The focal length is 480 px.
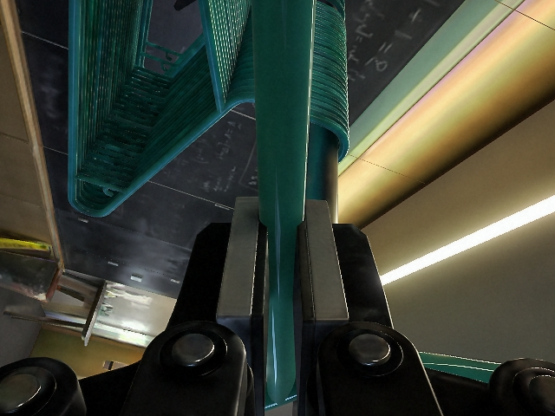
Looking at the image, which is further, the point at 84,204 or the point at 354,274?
the point at 84,204

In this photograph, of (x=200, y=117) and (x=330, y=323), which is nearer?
(x=330, y=323)

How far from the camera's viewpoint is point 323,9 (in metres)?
0.504

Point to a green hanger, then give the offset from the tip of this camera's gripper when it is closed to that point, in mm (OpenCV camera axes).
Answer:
(210, 27), offset (-46, -129, 224)

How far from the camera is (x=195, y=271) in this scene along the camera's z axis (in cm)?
7.8

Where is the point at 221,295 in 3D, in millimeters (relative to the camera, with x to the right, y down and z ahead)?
(-8, 12, 67)

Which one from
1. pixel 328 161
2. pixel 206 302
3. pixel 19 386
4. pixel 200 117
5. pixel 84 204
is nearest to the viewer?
pixel 19 386

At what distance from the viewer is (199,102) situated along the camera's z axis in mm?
447

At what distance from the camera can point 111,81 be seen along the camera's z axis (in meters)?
0.499

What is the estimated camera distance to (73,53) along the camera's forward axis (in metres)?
0.353

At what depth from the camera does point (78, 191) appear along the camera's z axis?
506 mm

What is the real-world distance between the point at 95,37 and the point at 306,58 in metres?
0.385

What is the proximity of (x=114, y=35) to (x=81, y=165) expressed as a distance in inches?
5.19

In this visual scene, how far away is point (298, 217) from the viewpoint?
0.082 m

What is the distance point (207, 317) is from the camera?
6.9cm

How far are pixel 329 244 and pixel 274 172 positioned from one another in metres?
0.015

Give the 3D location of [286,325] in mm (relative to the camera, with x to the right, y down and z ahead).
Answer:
(2, 26, 105)

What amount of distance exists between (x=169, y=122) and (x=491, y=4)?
1.436 metres
